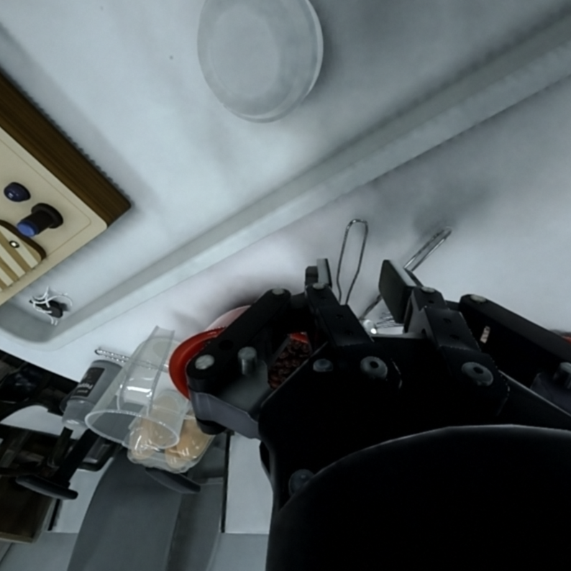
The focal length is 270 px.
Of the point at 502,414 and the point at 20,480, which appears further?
the point at 20,480

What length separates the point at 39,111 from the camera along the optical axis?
0.481 feet

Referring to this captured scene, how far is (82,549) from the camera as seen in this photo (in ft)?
3.427

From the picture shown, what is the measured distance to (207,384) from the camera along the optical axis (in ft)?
0.254

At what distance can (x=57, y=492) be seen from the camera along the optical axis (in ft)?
3.521

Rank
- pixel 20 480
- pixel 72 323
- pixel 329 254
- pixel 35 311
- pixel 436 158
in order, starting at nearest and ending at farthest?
pixel 436 158
pixel 329 254
pixel 72 323
pixel 35 311
pixel 20 480

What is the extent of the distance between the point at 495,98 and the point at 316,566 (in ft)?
0.529

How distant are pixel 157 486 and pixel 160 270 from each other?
1.297m

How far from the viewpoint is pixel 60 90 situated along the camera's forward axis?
14.1 cm

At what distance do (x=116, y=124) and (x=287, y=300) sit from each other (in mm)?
143

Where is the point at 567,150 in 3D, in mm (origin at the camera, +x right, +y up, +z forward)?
(156, 76, 147)

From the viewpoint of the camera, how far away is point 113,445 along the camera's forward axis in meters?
1.388

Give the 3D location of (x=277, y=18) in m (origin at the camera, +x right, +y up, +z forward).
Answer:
(-0.002, 0.068, 0.066)

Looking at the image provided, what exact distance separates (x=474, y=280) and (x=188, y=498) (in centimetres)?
153.1

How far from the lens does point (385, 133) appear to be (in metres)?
0.133

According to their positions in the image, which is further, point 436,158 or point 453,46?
point 436,158

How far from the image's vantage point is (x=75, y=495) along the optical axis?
1127 mm

